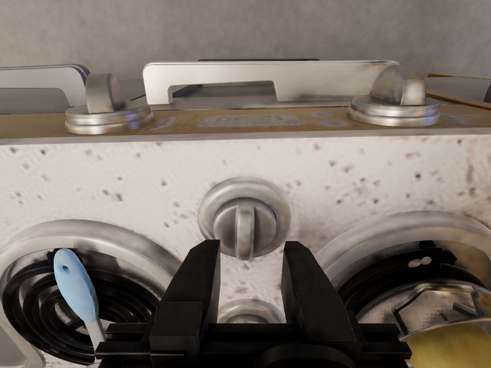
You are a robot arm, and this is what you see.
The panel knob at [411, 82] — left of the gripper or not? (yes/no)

no

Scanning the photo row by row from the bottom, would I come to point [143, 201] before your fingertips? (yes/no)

no

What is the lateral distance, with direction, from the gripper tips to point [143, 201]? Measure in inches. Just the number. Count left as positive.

2.3

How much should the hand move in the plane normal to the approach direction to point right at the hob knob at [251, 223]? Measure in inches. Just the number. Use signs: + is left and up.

(0.0, 0.6)

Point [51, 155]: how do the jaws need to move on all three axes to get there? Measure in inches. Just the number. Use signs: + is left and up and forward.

(4.0, 1.8, 1.0)

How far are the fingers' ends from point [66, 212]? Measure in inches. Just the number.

4.3

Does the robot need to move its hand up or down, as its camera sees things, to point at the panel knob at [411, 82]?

up

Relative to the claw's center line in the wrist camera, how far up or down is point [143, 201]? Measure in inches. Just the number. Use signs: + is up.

0.7

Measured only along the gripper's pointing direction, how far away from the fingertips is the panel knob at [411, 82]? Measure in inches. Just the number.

2.3

